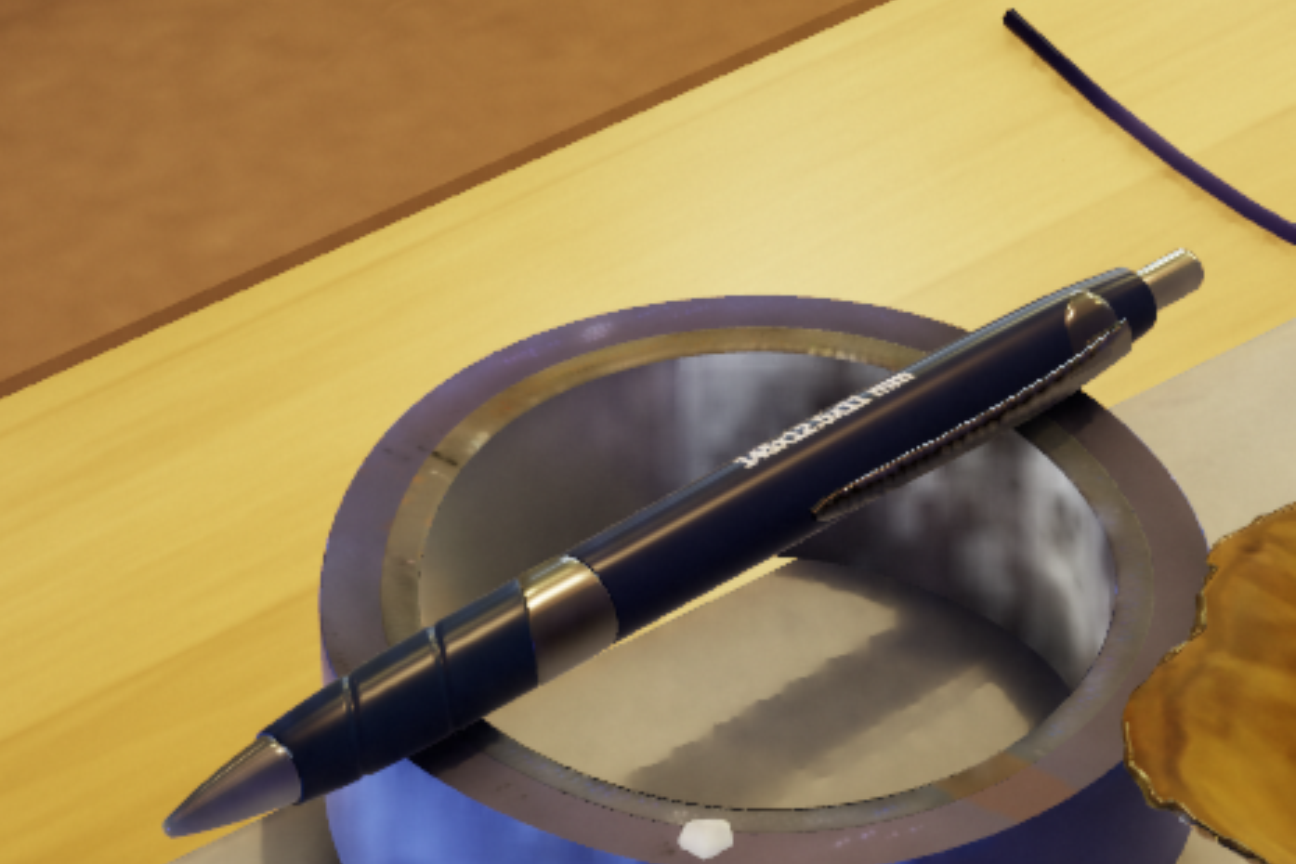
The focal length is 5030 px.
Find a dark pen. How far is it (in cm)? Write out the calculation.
Pixel: (486, 675)
Edge pixels: (657, 501), (707, 593)
Span in pixels = √((707 − 657)² + (593 − 501)²) = 105 px
True span ≈ 1.1 cm
Depth = focal length × true span ÷ span in pixels = 5030 × 1.1 ÷ 105 = 52.7 cm
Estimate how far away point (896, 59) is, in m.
1.961
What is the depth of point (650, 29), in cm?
196.4
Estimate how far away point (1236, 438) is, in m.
0.593
